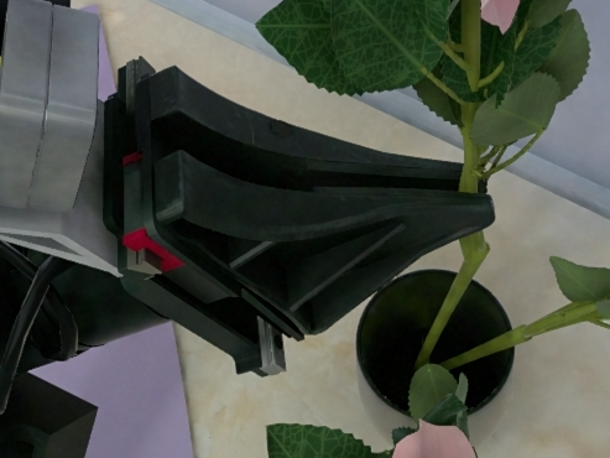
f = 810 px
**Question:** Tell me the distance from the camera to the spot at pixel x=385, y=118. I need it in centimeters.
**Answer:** About 66.0 cm

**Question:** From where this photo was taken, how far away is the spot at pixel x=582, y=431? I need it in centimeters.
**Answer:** About 56.8 cm

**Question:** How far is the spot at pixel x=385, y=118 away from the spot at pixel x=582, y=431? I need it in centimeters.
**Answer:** About 27.5 cm

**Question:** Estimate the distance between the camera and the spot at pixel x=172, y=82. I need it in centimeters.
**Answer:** About 24.8 cm

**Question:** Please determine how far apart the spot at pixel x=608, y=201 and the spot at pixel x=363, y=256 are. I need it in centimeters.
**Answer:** About 39.7 cm

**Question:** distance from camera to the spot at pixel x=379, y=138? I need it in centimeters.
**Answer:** About 65.6 cm

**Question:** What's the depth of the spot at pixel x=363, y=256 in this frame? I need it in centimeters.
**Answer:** About 28.2 cm

